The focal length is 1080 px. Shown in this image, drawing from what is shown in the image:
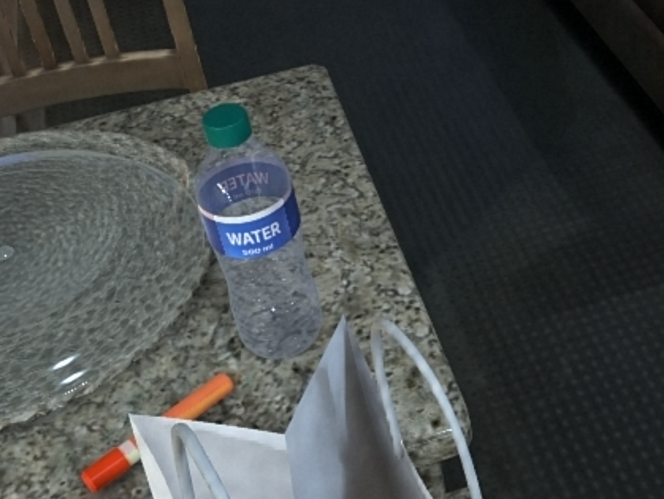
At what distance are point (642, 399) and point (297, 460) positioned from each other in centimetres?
154.2

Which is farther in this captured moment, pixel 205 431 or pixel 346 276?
pixel 346 276

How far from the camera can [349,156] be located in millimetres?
976

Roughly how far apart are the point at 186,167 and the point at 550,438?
1.114 meters

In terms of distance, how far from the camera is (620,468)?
182.0 cm

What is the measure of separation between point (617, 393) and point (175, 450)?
5.408ft

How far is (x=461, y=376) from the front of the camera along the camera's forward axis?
2031 millimetres

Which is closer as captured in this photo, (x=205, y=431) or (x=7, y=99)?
(x=205, y=431)

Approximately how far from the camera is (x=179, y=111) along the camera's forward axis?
1.071 metres

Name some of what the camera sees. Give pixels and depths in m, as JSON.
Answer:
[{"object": "round plate", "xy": [22, 254], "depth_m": 0.894}, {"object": "clear water bottle", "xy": [268, 268], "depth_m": 0.739}, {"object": "chair", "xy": [111, 70], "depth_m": 1.598}]

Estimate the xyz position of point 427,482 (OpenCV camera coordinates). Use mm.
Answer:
(69, 168, 777)

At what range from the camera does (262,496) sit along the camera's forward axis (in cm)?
51.3

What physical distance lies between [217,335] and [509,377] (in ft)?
4.126

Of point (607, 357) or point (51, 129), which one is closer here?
point (51, 129)

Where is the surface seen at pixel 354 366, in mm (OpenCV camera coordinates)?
(11, 59, 542)

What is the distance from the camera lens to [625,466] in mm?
1821

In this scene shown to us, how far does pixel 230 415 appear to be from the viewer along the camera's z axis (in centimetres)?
77.4

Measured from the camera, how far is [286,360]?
2.638 ft
